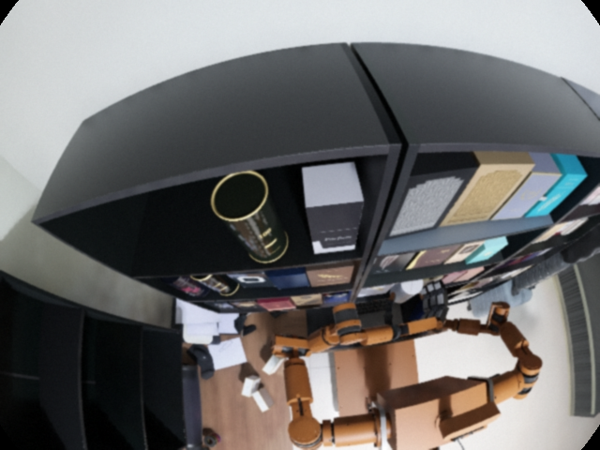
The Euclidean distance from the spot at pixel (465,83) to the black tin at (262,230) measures 0.369 meters.
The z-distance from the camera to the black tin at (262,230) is 0.372 meters.
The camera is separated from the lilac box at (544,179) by 0.308 meters.
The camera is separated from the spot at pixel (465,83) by 0.249 meters.
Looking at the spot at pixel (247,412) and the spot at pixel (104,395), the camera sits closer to the spot at pixel (104,395).
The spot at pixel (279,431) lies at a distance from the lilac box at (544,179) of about 1.462 meters.
